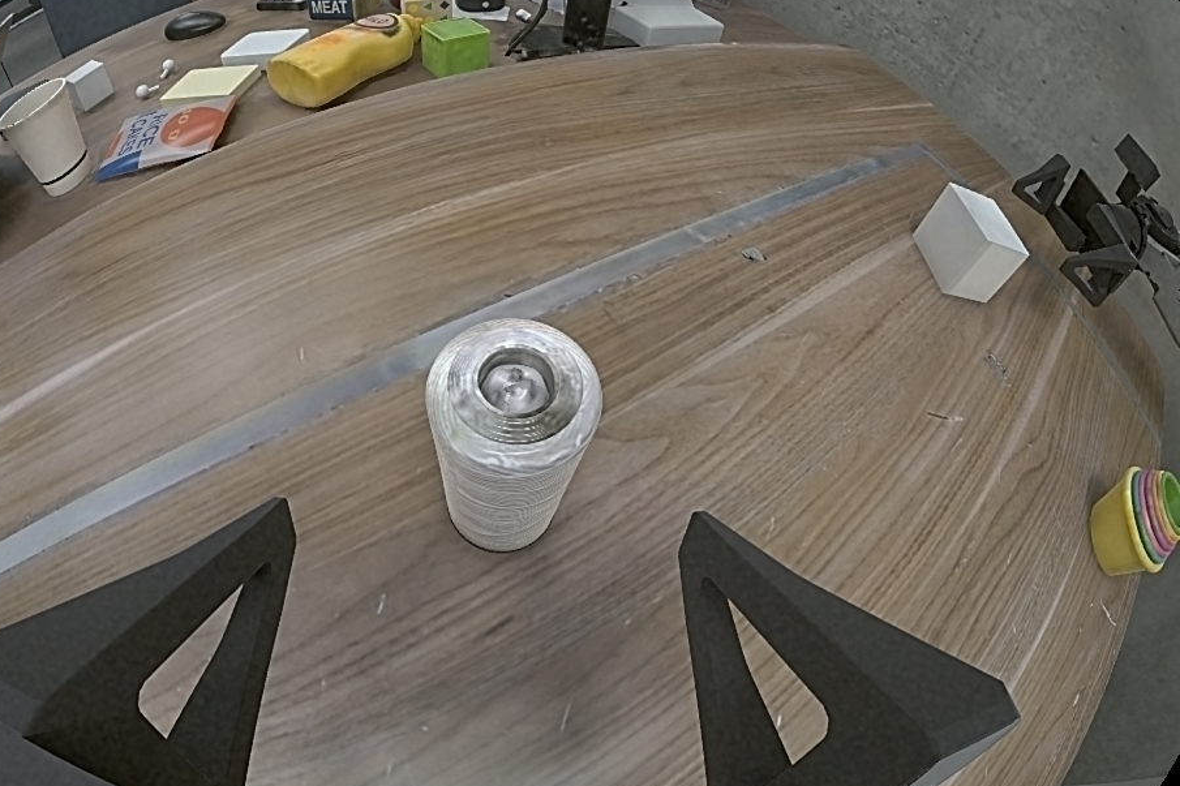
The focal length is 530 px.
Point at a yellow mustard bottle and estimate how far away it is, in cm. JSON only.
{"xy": [335, 71], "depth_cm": 42.2}
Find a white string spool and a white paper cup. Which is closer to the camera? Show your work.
White string spool: at (532, 422), depth: about 13.3 cm
White paper cup: at (37, 136), depth: about 32.2 cm
Compare the depths: 13.3 < 32.2
Closer: white string spool
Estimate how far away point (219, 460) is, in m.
0.227
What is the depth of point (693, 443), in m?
0.247
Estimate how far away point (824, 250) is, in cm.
33.2
